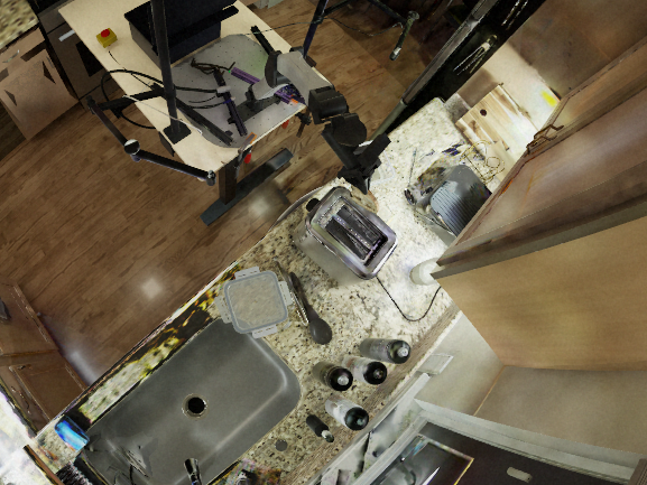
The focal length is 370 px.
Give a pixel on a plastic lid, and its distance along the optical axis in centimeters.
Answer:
(265, 295), 114.9 centimeters

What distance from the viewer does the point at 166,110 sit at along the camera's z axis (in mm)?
1236

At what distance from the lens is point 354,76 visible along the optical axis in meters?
2.561

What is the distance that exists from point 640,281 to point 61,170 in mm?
2581

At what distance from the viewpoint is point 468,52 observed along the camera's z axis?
1276 mm

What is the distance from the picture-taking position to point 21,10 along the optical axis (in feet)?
3.642

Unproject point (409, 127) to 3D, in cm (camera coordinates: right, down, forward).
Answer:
(35.6, -47.1, 144.9)

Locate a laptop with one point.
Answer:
(187, 0)

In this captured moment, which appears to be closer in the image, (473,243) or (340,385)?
(473,243)

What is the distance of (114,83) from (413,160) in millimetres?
1901

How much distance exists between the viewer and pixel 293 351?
113.5 centimetres

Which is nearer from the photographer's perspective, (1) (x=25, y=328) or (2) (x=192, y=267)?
(1) (x=25, y=328)

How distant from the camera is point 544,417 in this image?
1.819ft

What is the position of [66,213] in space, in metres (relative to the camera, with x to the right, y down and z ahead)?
(-1.516, -0.171, 1.833)

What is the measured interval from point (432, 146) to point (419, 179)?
0.179 meters

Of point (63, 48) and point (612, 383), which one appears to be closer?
point (612, 383)

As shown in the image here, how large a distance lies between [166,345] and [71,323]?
116.1 cm

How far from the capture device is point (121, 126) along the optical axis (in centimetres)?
203.3

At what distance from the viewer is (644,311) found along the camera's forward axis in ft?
1.269

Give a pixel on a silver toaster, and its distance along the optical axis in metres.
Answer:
(333, 248), 1.033 metres
